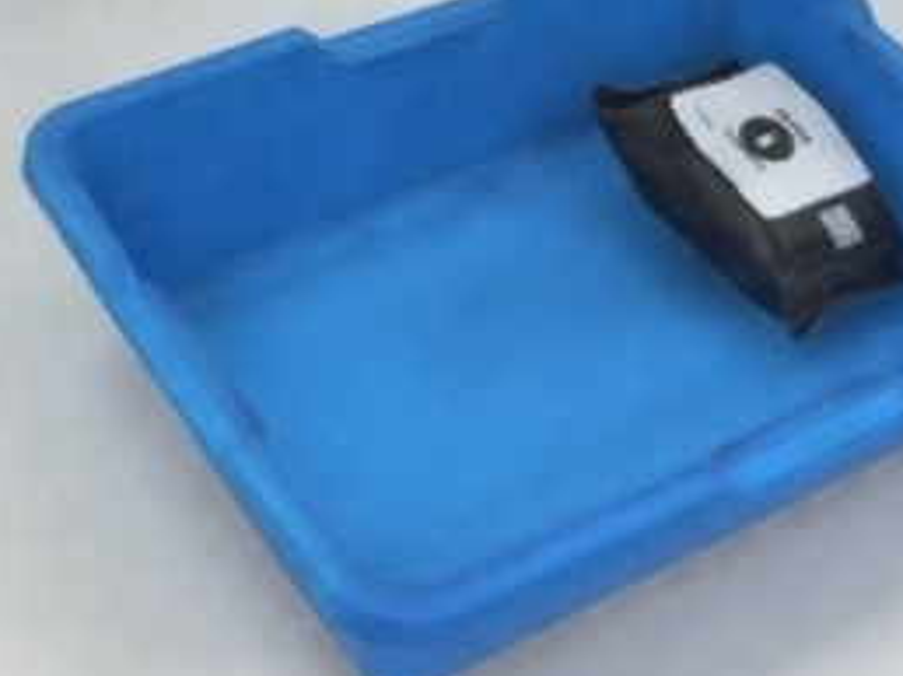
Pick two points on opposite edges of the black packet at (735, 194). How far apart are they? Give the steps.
True size ~ 7.5 cm
Opposite edges: (678, 234), (836, 124)
Apparent size = sqrt((836 - 678)**2 + (234 - 124)**2) = 193 px
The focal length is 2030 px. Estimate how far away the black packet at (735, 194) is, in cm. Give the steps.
Depth = focal length * true size / apparent size = 2030 * 7.5 / 193 = 78.9 cm
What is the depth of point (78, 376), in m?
0.689
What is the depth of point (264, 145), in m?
0.722
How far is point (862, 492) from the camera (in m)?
0.677
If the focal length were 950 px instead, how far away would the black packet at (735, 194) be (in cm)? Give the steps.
Depth = focal length * true size / apparent size = 950 * 7.5 / 193 = 36.9 cm
